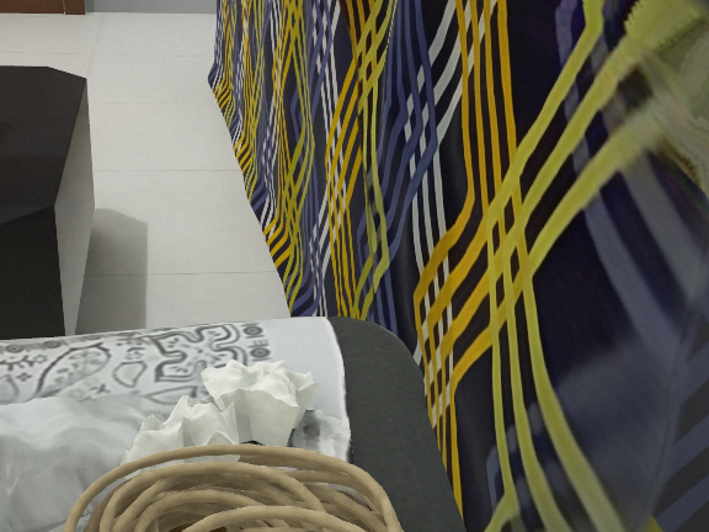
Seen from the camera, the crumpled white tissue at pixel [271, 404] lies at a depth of 38.3 centimetres.
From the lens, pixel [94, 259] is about 140.8 centimetres away.
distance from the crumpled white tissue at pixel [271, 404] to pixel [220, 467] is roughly 6.6 centimetres
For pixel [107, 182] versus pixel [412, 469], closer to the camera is pixel [412, 469].
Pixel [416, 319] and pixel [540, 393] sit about 25.2 centimetres from each other.
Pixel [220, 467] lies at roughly 31.9 centimetres from the camera.
